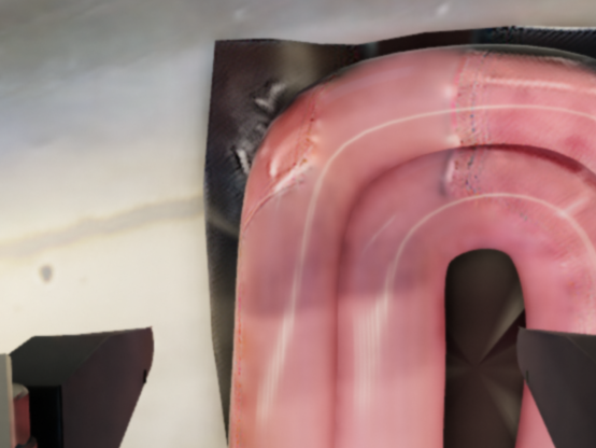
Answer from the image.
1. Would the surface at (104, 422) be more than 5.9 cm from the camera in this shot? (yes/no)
yes
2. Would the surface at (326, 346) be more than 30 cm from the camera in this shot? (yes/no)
no
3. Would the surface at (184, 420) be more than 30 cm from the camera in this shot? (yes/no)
no
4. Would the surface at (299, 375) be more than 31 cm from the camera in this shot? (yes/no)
no
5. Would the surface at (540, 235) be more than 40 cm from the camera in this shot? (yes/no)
no
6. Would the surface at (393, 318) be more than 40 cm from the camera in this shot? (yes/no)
no
